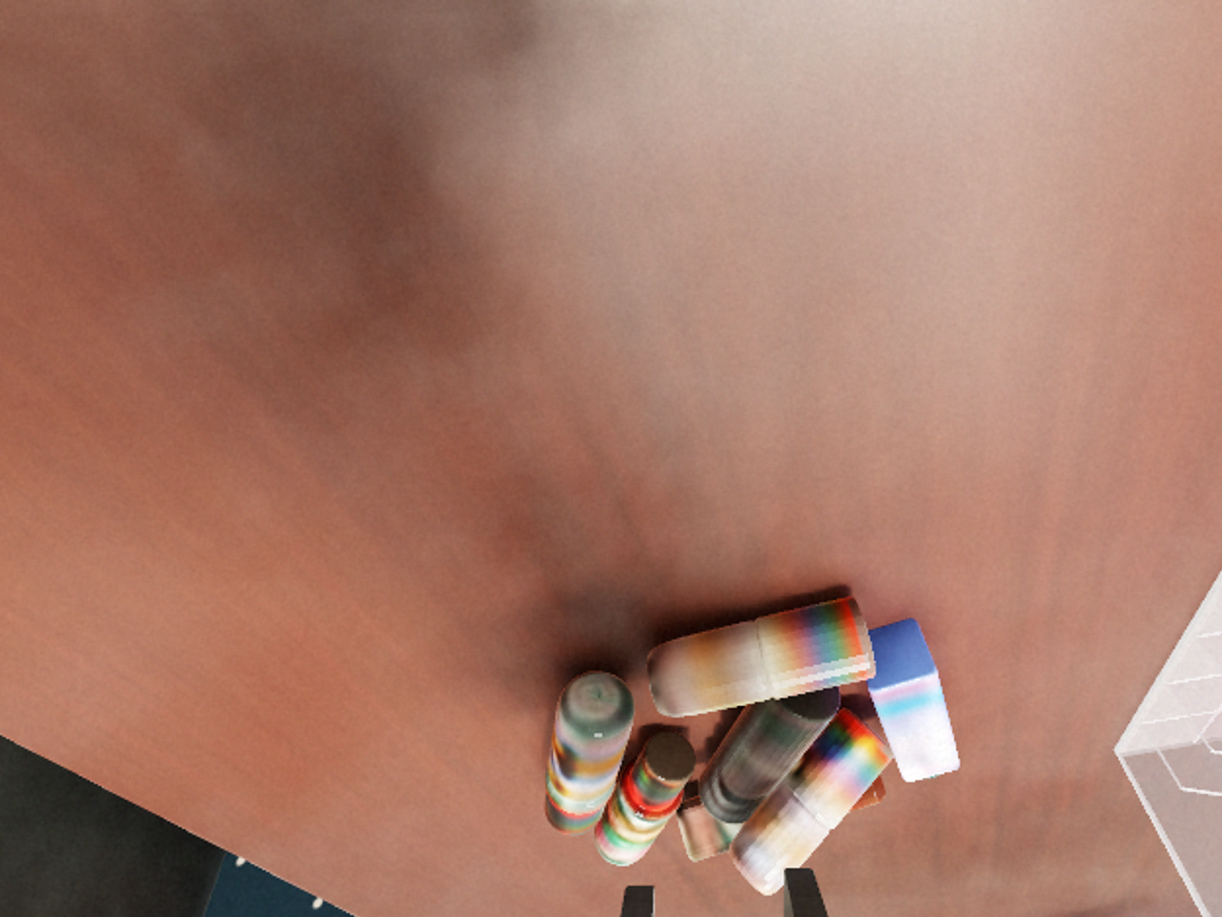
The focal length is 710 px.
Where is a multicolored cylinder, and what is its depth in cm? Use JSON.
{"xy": [673, 757], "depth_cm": 23.0}
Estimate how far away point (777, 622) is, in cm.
19.3
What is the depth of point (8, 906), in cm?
22.6
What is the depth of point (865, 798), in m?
0.240
